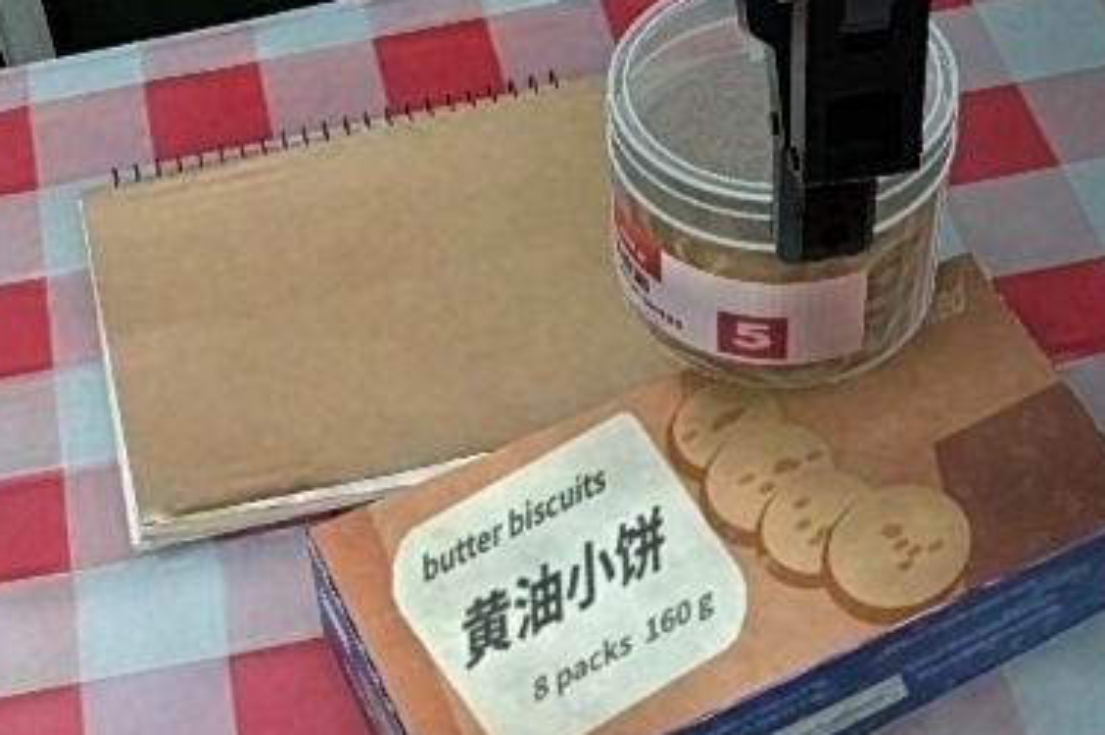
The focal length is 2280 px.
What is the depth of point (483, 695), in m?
0.560
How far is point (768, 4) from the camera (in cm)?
47.4
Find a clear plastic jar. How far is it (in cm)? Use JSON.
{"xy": [836, 321], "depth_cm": 54.4}
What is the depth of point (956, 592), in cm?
56.6
